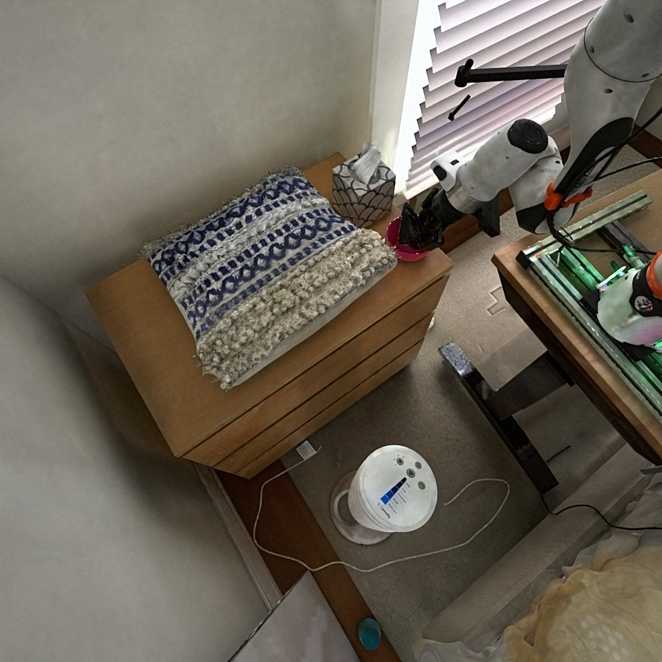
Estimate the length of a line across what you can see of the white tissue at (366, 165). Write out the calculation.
Physical size ≈ 8.4 cm
Opposite edges: (360, 179), (376, 145)
Apparent size = √((376 − 360)² + (179 − 145)²) = 38 px
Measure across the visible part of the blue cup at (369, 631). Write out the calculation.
Physical size ≈ 9.5 cm
Opposite edges: (369, 618), (369, 649)
Apparent size = 649 − 618 = 31 px
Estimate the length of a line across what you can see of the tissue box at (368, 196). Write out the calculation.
Physical size ≈ 16.6 cm
Opposite edges: (346, 161), (381, 217)
Apparent size = √((381 − 346)² + (217 − 161)²) = 66 px
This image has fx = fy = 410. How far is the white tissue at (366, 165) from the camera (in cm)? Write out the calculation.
Distance from the camera = focal length × physical size ÷ apparent size = 410 × 8.4 ÷ 38 = 90.6 cm
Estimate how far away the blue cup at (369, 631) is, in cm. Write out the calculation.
Distance from the camera = focal length × physical size ÷ apparent size = 410 × 9.5 ÷ 31 = 125.6 cm
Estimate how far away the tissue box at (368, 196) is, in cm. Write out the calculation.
Distance from the camera = focal length × physical size ÷ apparent size = 410 × 16.6 ÷ 66 = 103.1 cm
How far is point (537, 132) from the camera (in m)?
0.669
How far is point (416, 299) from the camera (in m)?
1.046
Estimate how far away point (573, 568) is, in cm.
96.5
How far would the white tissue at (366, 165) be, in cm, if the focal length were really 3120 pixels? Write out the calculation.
Distance from the camera = focal length × physical size ÷ apparent size = 3120 × 8.4 ÷ 38 = 689.7 cm
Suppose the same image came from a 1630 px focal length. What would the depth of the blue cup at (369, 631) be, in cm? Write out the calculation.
Distance from the camera = focal length × physical size ÷ apparent size = 1630 × 9.5 ÷ 31 = 499.5 cm
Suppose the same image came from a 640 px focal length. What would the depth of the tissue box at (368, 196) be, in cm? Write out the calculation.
Distance from the camera = focal length × physical size ÷ apparent size = 640 × 16.6 ÷ 66 = 161.0 cm
